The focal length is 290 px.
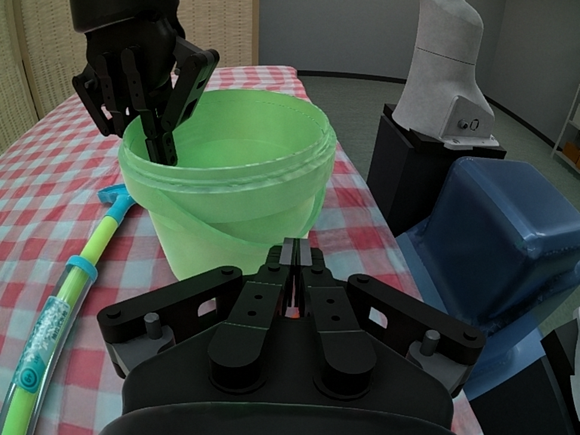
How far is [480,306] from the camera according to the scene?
1.051ft

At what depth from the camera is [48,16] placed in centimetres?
61.0

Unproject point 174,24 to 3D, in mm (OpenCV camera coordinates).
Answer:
(-72, -121, 144)

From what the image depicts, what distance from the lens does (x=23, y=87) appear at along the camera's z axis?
678 mm

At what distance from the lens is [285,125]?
0.236m

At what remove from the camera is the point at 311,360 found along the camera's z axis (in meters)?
0.068

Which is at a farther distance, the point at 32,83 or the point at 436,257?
the point at 32,83

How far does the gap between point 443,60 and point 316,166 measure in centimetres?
37.4

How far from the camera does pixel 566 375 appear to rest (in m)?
0.139

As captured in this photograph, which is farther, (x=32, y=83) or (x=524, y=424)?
(x=32, y=83)

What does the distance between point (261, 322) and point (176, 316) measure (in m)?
0.034

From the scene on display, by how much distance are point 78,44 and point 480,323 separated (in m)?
1.393

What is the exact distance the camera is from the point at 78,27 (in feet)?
0.375

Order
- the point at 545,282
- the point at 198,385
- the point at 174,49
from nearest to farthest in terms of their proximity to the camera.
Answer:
1. the point at 198,385
2. the point at 174,49
3. the point at 545,282

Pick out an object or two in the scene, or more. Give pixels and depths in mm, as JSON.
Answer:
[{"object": "toy water gun", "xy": [19, 399], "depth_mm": 103}]

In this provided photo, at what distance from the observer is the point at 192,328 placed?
0.095 m

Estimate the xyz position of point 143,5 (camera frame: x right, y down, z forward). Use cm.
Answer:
(-8.2, -12.0, 11.8)
